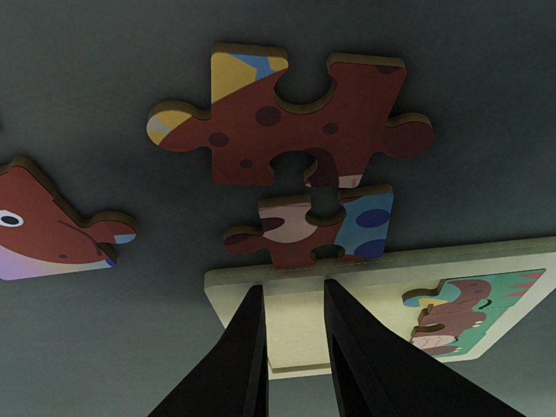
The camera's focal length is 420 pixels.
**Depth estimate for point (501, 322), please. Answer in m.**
Approximately 0.158 metres.

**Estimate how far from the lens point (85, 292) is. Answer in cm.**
Looks like 12.7 centimetres.

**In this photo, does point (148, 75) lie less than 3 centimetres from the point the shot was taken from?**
nope

